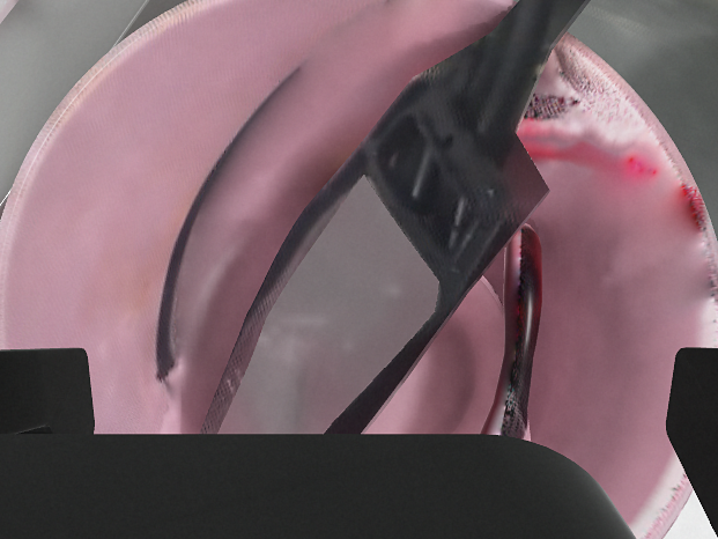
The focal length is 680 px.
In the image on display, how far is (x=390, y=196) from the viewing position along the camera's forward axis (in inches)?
12.10

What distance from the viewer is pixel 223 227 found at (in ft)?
1.32

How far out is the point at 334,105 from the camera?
1.216 feet

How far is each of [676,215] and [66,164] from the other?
9.95 inches

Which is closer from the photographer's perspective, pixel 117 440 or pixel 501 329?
pixel 117 440

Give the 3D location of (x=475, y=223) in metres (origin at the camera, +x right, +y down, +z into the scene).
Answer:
(0.050, -0.020, 0.296)

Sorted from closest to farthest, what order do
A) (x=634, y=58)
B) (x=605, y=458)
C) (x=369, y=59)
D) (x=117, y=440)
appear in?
1. (x=117, y=440)
2. (x=605, y=458)
3. (x=369, y=59)
4. (x=634, y=58)

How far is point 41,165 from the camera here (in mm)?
273

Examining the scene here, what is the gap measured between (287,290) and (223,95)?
10.4 cm

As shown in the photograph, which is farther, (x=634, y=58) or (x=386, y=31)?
(x=634, y=58)

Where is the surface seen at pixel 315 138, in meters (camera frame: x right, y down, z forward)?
(-0.025, -0.075, 0.390)

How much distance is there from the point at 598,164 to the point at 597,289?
0.06 m

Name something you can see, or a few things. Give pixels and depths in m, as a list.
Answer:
- kitchen utensil [287, 376]: 0.322 m

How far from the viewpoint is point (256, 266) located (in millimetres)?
406

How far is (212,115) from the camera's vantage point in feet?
1.13

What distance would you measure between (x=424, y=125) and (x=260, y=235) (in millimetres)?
144

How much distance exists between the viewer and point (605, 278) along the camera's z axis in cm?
32.7

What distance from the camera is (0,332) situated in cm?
24.8
